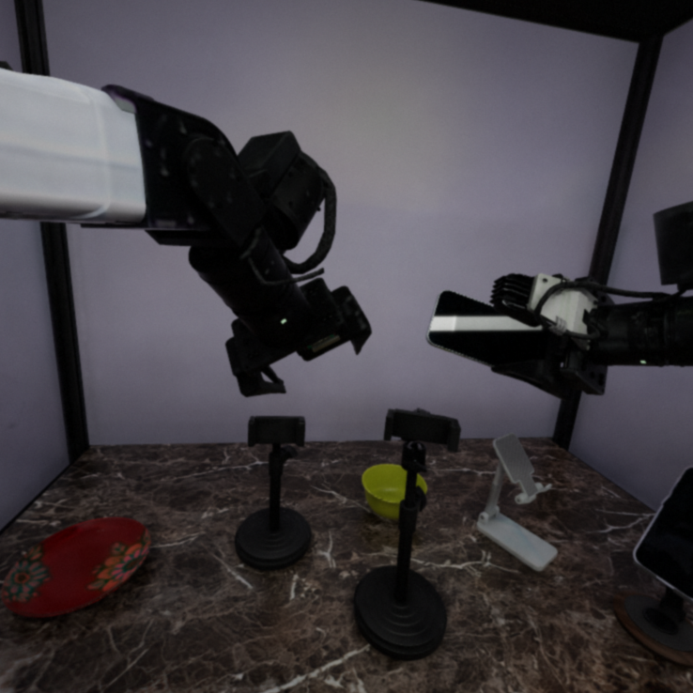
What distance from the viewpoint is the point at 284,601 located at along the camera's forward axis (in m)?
0.459

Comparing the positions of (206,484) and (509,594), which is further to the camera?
(206,484)

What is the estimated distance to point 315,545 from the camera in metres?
0.551

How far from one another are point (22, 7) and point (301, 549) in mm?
988

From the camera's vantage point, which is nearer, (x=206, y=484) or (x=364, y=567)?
(x=364, y=567)

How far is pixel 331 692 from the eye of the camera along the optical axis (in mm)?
368

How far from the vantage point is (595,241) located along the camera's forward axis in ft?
2.908

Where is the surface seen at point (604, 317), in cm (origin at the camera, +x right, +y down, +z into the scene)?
(23.0, -2.6, 32.2)

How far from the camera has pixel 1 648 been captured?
1.264 feet

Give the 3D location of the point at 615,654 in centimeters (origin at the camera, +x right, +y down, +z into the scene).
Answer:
(31.3, 35.7, 42.5)

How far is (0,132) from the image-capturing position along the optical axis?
0.128m

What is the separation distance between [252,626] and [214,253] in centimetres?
43.3

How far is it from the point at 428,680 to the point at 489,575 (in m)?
0.182

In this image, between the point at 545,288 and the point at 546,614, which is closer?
the point at 545,288

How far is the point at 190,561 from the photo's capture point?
50.8cm

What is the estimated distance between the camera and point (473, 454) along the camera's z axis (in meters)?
0.849

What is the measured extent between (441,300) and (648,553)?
1.374 feet

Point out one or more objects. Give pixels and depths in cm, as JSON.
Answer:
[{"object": "red flowered dish", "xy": [33, 585], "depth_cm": 44.9}, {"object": "white phone stand", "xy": [541, 557], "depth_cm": 54.7}, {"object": "black phone stand", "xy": [379, 604], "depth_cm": 44.3}]
